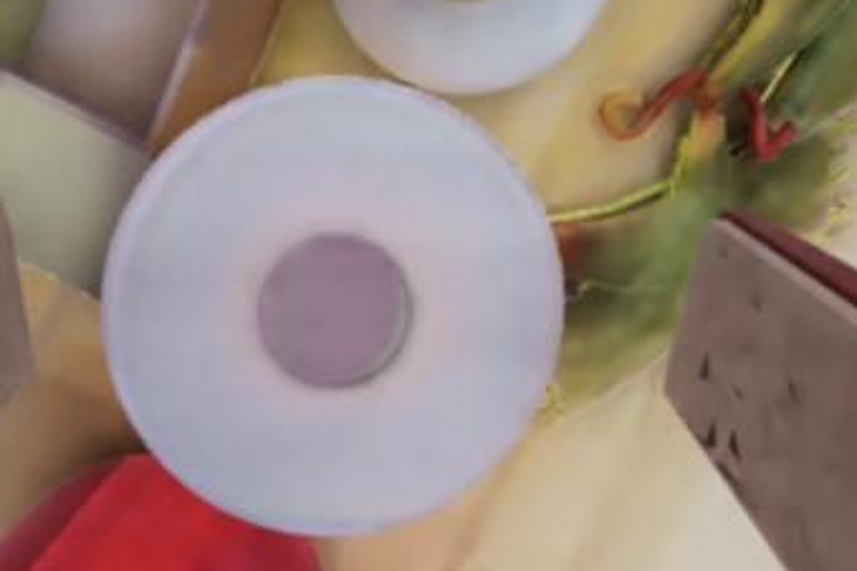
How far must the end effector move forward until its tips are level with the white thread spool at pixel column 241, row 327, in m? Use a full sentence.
The fingertips would come level with the white thread spool at pixel column 241, row 327 after a forward move of 0.008 m.
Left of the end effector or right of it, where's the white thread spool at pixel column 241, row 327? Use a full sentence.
To bring the tool in line with the white thread spool at pixel column 241, row 327, nudge it left.
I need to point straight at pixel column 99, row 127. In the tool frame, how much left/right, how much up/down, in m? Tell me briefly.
Shift 0.045 m left and 0.010 m up.
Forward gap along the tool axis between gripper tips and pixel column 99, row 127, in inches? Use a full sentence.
Counting only the direction the gripper points, pixel column 99, row 127 is ahead of the jaw tips by 1.7 in.
